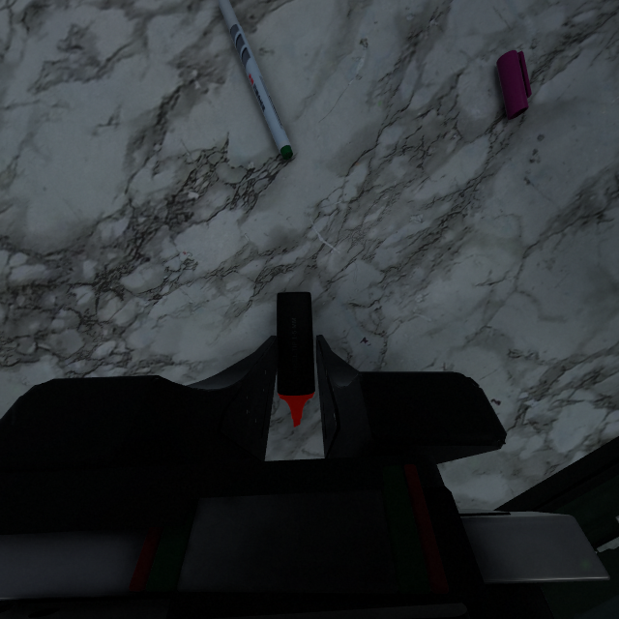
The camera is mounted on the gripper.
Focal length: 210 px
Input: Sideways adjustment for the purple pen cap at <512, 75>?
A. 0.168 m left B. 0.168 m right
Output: B
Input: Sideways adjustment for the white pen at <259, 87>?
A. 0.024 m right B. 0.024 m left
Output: B
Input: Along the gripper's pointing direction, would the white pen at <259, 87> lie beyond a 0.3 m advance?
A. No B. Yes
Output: A
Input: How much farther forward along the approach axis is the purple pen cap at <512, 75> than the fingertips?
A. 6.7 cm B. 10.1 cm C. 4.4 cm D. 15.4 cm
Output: D
